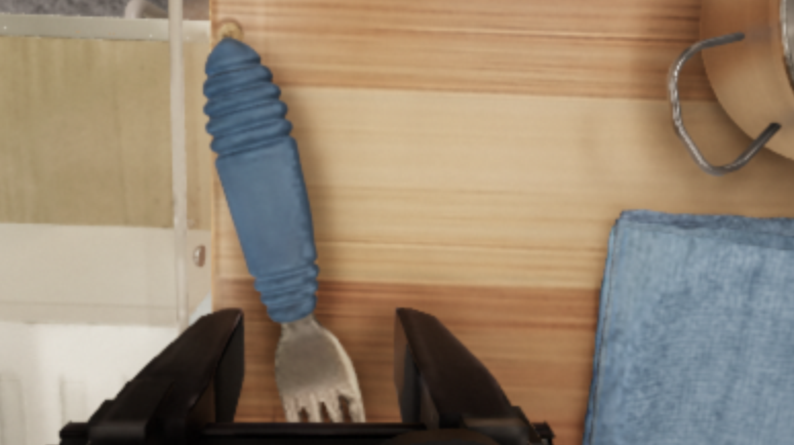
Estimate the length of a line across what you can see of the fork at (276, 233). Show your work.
Physical size ~ 2.1 cm
Edges: (240, 243), (313, 224)
Size in the image = sqrt((313 - 240)**2 + (243 - 224)**2) = 75 px
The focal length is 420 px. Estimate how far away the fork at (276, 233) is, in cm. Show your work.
Depth = focal length * physical size / size in the image = 420 * 2.1 / 75 = 11.8 cm
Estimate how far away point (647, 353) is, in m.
0.130
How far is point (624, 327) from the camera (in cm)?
12.9
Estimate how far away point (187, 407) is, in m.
0.080
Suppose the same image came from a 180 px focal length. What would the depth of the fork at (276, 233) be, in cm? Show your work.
Depth = focal length * physical size / size in the image = 180 * 2.1 / 75 = 5.0 cm
